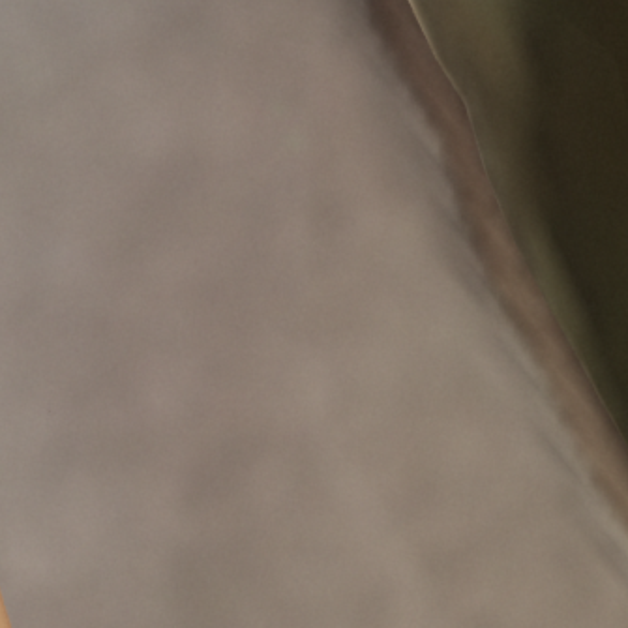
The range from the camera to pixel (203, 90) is 62.8cm.
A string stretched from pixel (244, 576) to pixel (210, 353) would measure 3.1cm.
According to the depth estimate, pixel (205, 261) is 62.8cm from the camera.
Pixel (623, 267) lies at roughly 56.5cm from the camera.
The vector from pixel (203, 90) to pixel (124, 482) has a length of 5.5cm.
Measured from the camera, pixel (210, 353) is 62.7cm away.
